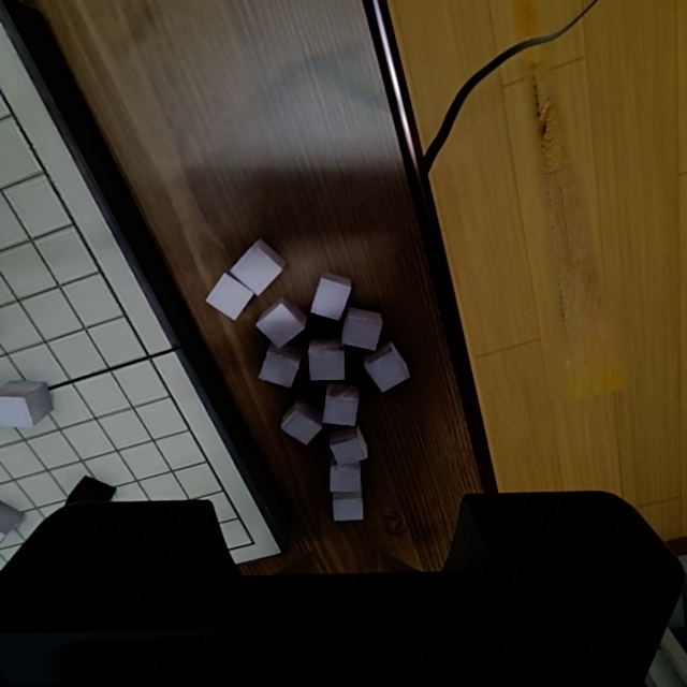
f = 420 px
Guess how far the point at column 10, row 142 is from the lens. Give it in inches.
approximately 4.3 in

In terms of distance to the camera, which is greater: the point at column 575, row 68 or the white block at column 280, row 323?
the point at column 575, row 68

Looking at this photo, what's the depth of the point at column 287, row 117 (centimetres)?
approximately 12.0 cm

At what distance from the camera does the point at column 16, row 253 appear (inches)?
approximately 4.7 in

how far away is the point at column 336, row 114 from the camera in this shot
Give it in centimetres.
approximately 11.9 cm

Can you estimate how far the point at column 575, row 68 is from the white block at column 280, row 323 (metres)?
approximately 0.896 m

